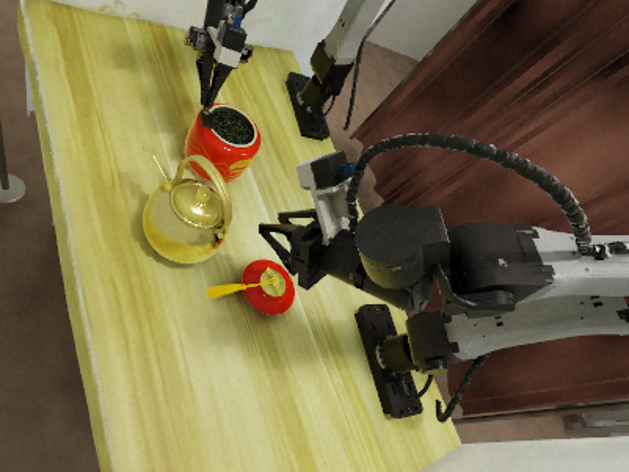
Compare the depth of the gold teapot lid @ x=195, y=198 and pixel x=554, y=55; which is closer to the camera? the gold teapot lid @ x=195, y=198
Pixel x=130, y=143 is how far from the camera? 63.0 cm
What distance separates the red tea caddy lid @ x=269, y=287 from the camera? 61.5 cm
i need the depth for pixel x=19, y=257 104.7 cm
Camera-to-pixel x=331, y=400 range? 61.8 cm
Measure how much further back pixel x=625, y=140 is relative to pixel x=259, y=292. 81.3 cm
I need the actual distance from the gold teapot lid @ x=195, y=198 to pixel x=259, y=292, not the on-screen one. 19.0 cm
